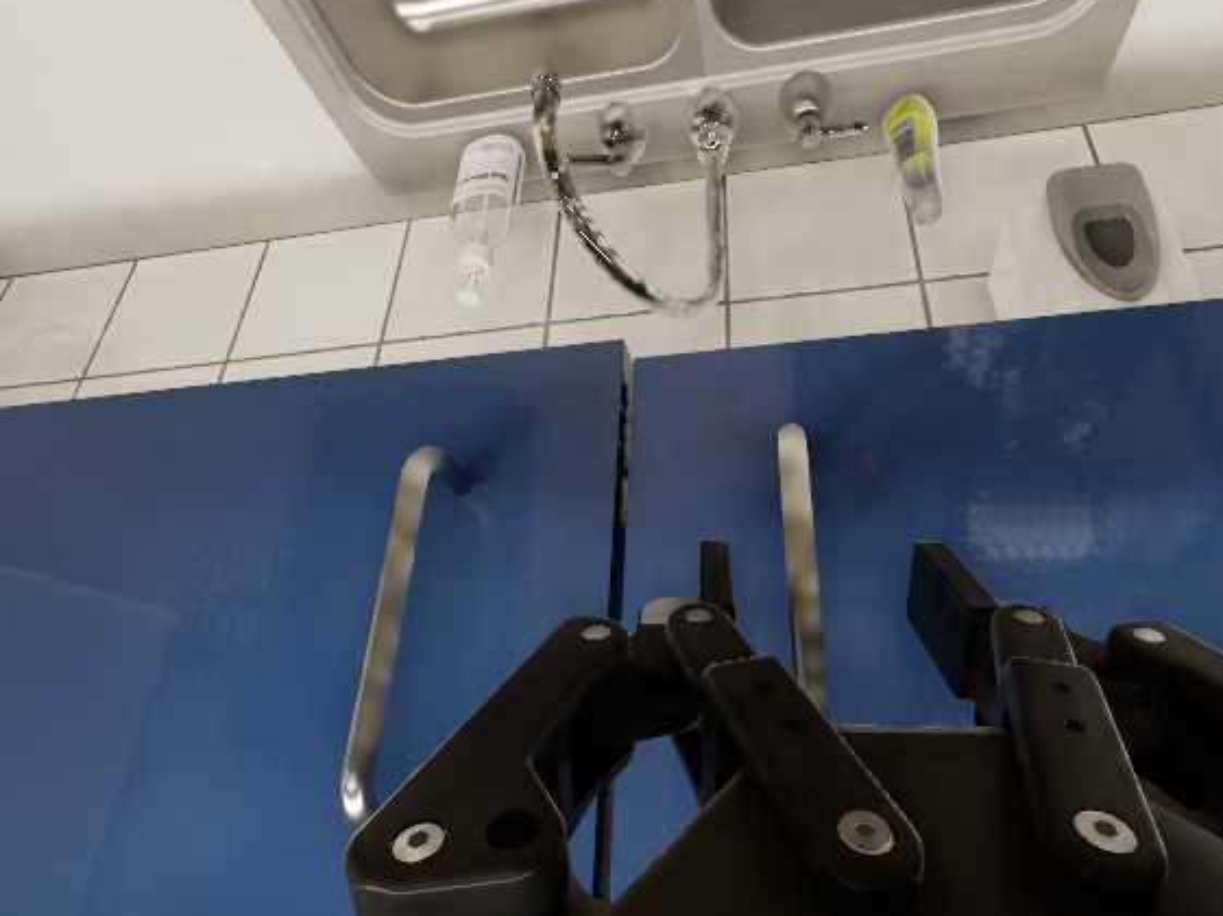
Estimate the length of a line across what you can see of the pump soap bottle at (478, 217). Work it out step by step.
True size ≈ 6.9 cm
Edges: (451, 213), (516, 224)
Size in pixels = √((516 - 451)² + (224 - 213)²) = 66 px
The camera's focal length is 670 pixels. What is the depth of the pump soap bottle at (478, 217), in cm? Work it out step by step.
Distance from the camera = focal length × true size / size in pixels = 670 × 6.9 / 66 = 70.0 cm
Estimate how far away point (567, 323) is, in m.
0.744
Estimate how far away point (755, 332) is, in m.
0.698
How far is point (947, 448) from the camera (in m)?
0.200
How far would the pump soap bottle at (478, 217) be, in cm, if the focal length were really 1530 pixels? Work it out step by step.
Distance from the camera = focal length × true size / size in pixels = 1530 × 6.9 / 66 = 160.0 cm
